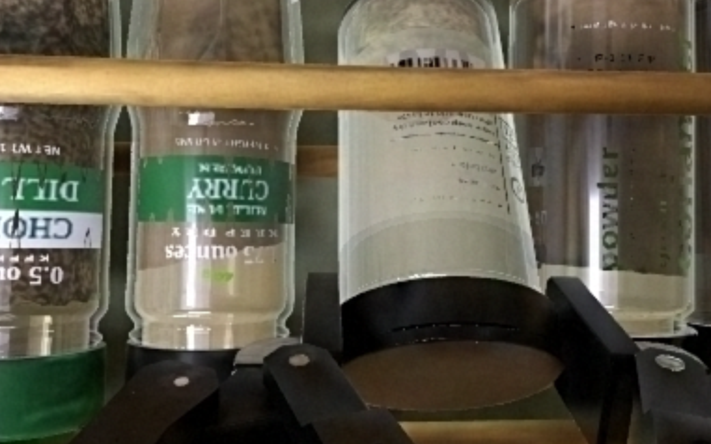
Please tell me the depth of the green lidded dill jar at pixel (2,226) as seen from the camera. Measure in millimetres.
around 161 mm
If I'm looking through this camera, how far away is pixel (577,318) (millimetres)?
around 149 mm
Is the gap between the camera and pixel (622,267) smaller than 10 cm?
nope
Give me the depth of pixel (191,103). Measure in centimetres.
around 15.1 cm
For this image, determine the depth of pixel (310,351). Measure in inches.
around 4.9 in
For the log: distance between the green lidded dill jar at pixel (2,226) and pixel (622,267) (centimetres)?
around 14.2 cm
